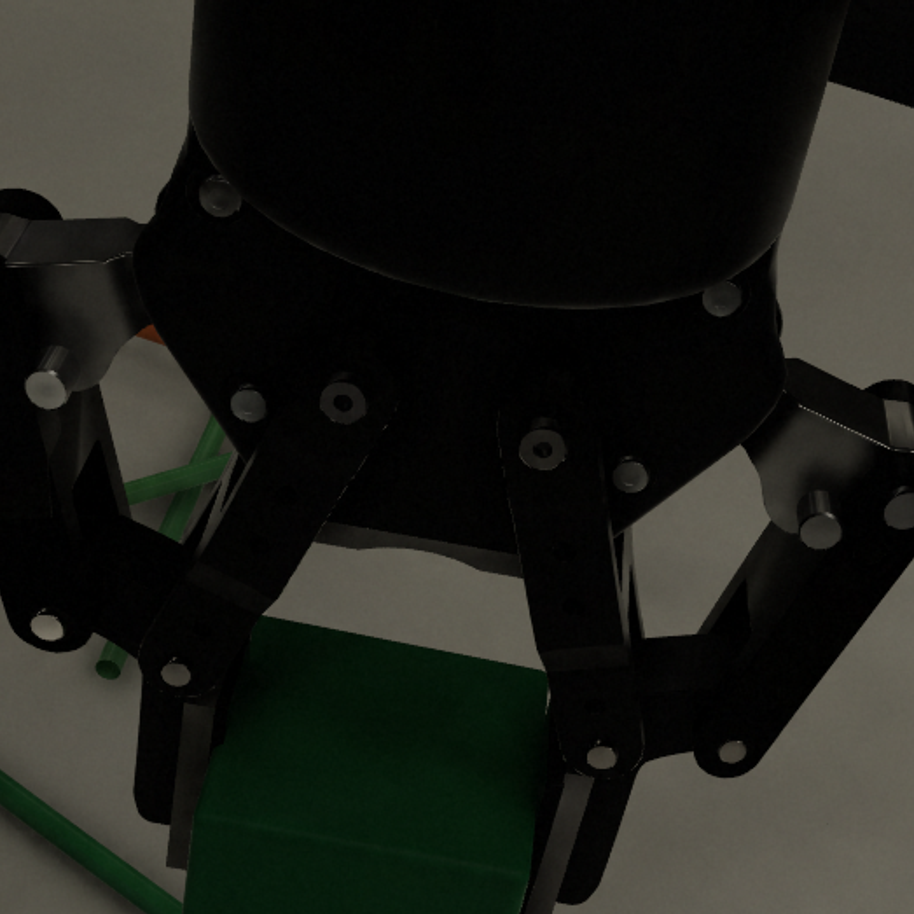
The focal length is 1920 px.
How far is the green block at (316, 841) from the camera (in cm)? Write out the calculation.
True span ≈ 4.9 cm
Edge pixels: (192, 817), (527, 882)
Apparent span = √((527 - 192)² + (882 - 817)²) = 341 px
Distance from the camera = focal length · true span / apparent span = 1920 · 4.9 / 341 = 27.6 cm
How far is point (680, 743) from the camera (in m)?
0.288
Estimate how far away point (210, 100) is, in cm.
21.7
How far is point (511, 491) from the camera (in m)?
0.248
